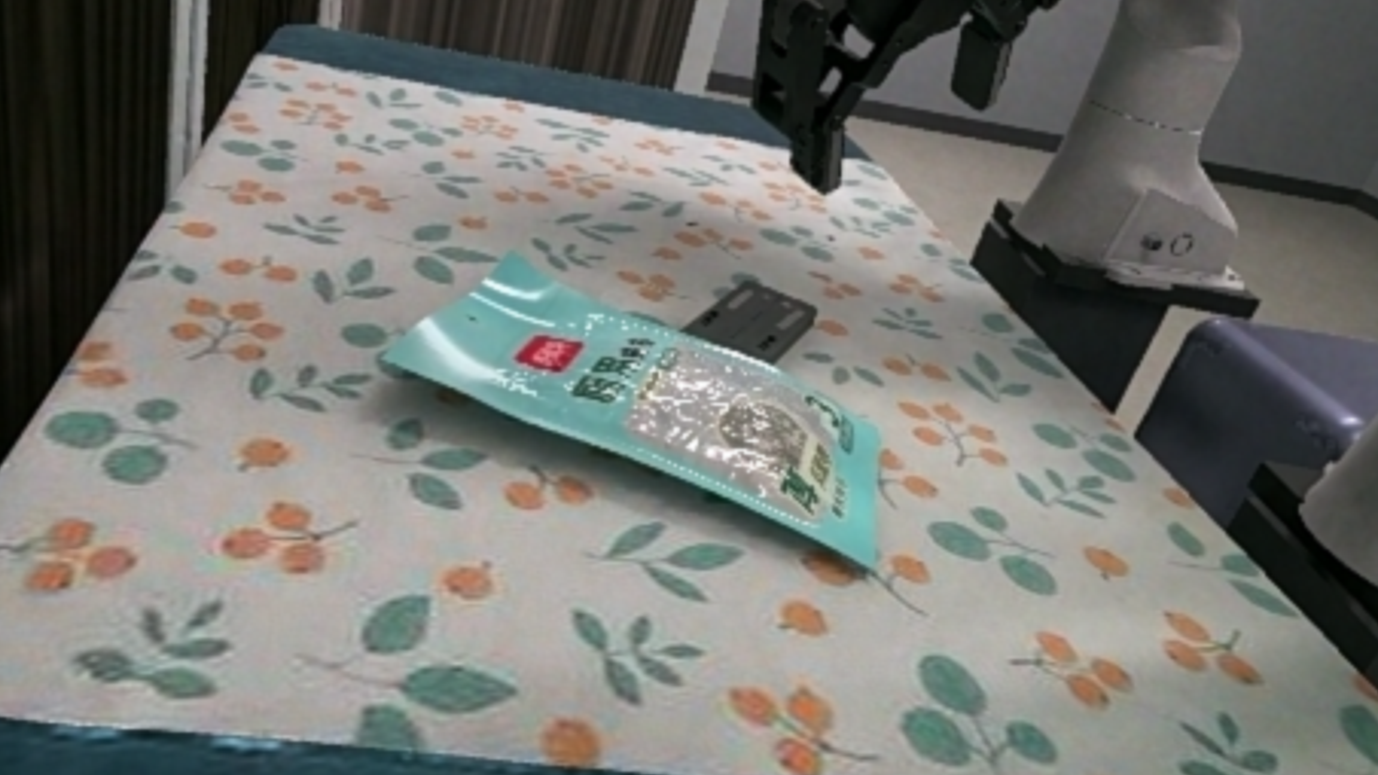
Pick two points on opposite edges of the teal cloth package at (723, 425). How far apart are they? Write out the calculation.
Actual span ≈ 27.8 cm
Endpoints: (447, 305), (874, 491)
Span in pixels = √((874 - 447)² + (491 - 305)²) = 466 px
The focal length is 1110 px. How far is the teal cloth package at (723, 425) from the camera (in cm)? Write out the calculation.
Distance from the camera = focal length · actual span / span in pixels = 1110 · 27.8 / 466 = 66.2 cm
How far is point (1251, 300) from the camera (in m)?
1.059
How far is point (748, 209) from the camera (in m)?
1.051
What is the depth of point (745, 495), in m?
0.583
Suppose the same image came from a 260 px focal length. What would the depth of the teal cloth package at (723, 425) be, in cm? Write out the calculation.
Distance from the camera = focal length · actual span / span in pixels = 260 · 27.8 / 466 = 15.5 cm
